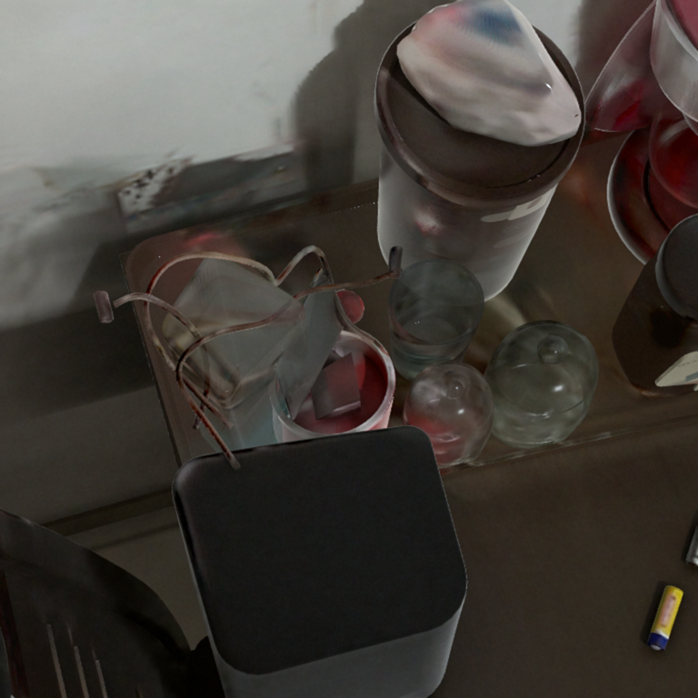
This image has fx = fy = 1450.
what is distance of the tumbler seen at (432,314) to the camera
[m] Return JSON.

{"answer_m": 1.21}

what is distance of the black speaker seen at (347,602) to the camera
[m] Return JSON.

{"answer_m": 0.93}

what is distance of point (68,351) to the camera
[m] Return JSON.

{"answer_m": 1.47}

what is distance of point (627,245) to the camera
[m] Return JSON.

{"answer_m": 1.25}

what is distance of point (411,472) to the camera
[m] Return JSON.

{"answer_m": 0.96}

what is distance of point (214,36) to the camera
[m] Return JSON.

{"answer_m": 1.07}

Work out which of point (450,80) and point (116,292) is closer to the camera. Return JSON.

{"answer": "point (450,80)"}

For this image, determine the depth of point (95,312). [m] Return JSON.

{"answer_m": 1.41}

